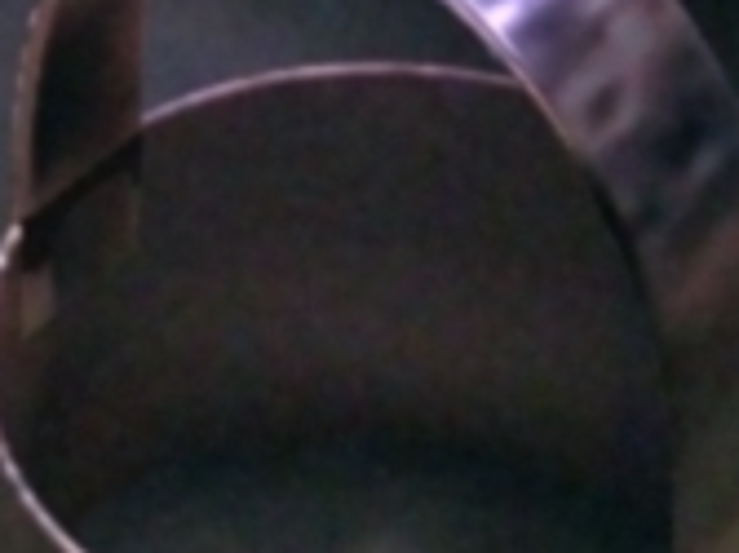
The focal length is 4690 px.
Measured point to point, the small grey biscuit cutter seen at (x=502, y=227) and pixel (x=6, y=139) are 5.2 centimetres apart.
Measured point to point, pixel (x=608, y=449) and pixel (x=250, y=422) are 2.5 centimetres apart.
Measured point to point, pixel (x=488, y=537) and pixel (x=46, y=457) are 3.3 centimetres apart.
